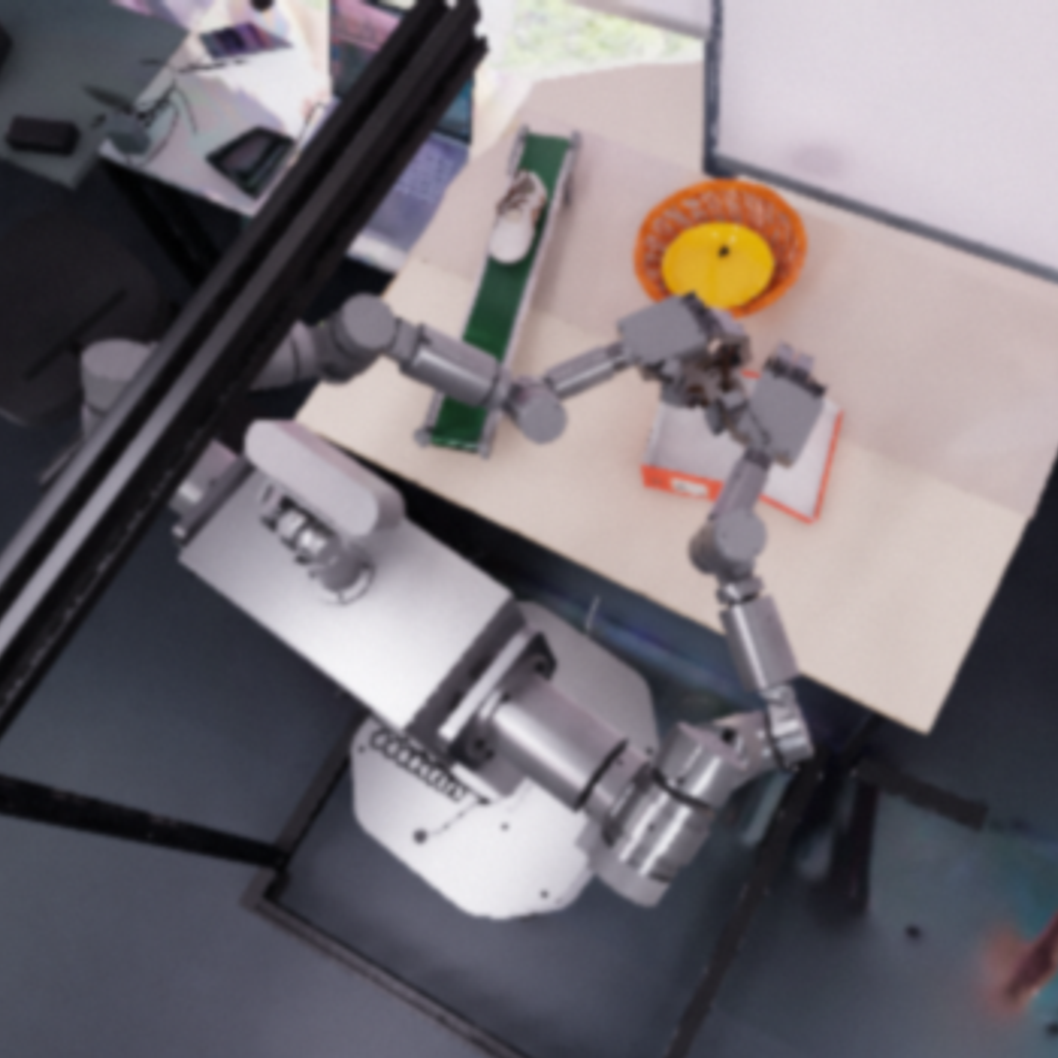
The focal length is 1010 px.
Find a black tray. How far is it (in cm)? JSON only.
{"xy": [273, 152], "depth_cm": 218.5}
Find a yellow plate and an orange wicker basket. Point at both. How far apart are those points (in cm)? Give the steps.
Yellow plate: at (681, 273), depth ≈ 185.4 cm
Orange wicker basket: at (651, 285), depth ≈ 178.2 cm
Gap in the image plane ≈ 7.5 cm
Depth gap = 185.4 − 178.2 = 7.2 cm
Total distance = √(gap in the image plane² + depth gap²) = √(7.5² + 7.2²) = 10.4 cm
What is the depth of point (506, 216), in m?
1.80
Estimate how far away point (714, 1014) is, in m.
2.12
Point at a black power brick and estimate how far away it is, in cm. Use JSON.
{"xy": [28, 128], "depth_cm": 222.9}
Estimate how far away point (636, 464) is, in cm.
175.2
